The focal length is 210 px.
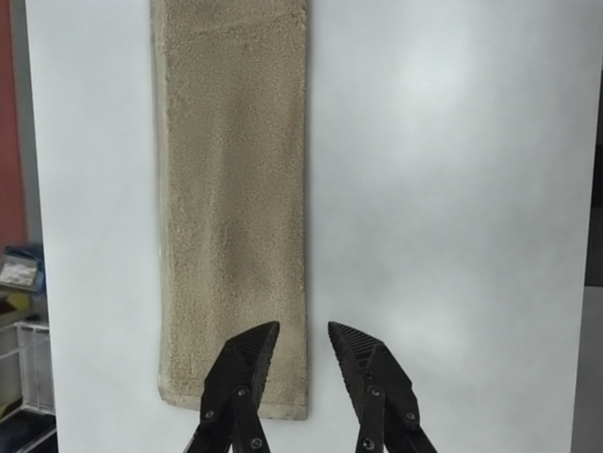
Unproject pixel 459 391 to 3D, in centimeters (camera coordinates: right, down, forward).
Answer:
(15.3, 16.1, 21.0)

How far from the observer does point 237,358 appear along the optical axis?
122 millimetres

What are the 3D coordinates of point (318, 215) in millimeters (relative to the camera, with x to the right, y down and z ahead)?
(17, -11, 216)

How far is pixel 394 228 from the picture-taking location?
0.683 ft

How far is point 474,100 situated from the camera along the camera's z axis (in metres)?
0.193

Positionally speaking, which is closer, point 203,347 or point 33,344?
point 203,347

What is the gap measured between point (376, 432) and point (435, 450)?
2.2 centimetres

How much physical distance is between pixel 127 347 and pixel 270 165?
0.934ft

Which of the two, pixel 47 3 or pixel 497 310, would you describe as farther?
pixel 47 3

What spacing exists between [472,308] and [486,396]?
0.087 metres

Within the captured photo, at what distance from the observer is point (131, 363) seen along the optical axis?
0.841 ft

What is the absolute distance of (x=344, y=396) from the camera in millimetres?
224

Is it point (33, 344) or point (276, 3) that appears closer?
point (276, 3)

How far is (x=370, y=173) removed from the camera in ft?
0.682

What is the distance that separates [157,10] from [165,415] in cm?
45.9

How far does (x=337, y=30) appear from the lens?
204 millimetres

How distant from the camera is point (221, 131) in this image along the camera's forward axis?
0.215m
